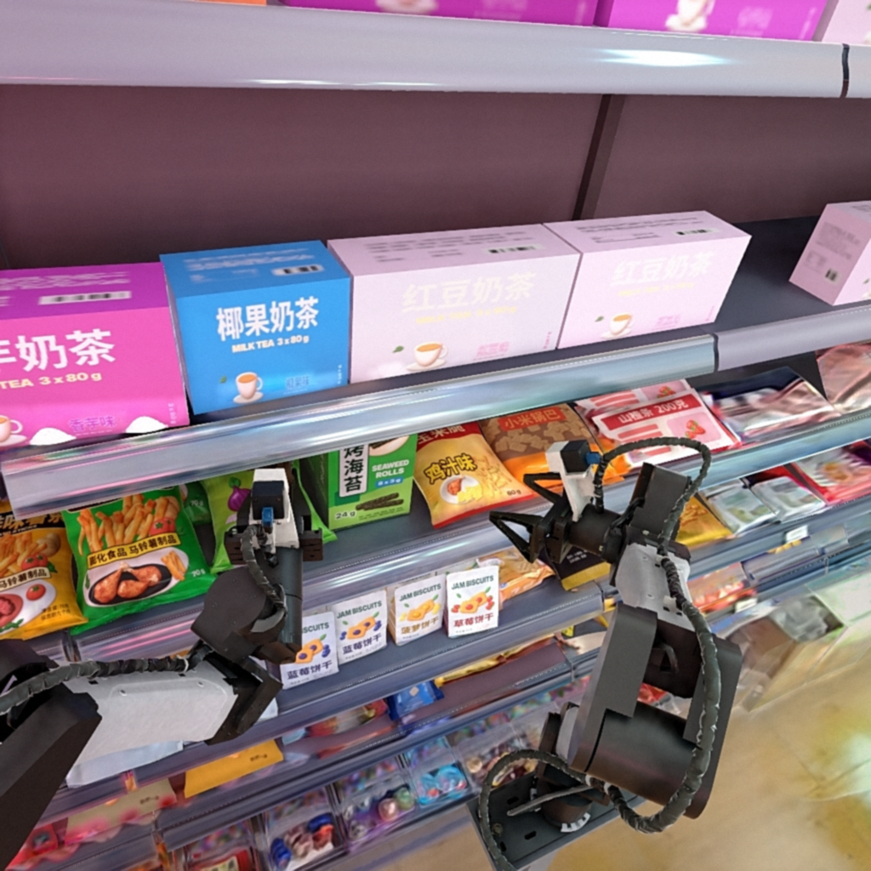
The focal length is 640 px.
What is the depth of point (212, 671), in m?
0.574
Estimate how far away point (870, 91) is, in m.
0.716
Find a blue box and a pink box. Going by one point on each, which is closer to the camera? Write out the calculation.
Blue box: pixel (223, 301), depth: about 60.7 cm
Pink box: pixel (620, 253), depth: about 79.4 cm
Depths: 60.7 < 79.4
Closer: blue box
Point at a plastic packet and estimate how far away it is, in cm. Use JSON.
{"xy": [774, 403], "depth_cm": 126.9}
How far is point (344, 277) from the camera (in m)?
0.652
